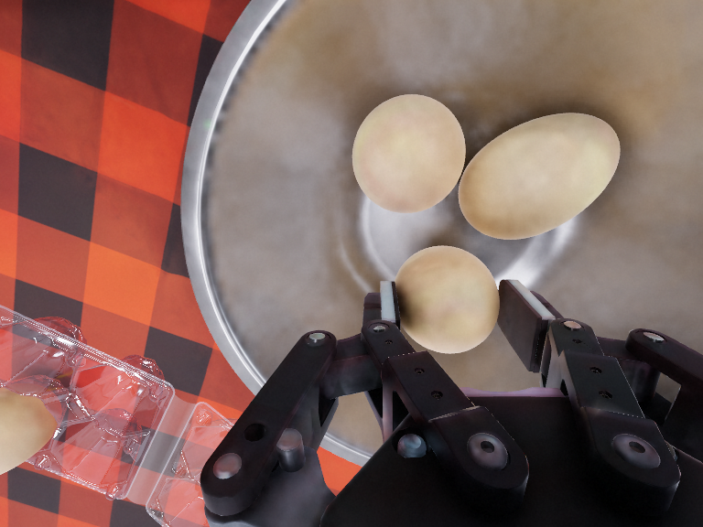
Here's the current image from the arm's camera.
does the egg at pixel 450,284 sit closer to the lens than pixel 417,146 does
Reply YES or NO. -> NO
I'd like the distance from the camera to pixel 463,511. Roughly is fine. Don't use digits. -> Six centimetres
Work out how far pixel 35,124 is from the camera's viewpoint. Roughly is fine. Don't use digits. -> Eighteen centimetres
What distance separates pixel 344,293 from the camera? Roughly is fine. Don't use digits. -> Nineteen centimetres
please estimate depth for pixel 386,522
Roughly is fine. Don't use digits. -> Six centimetres
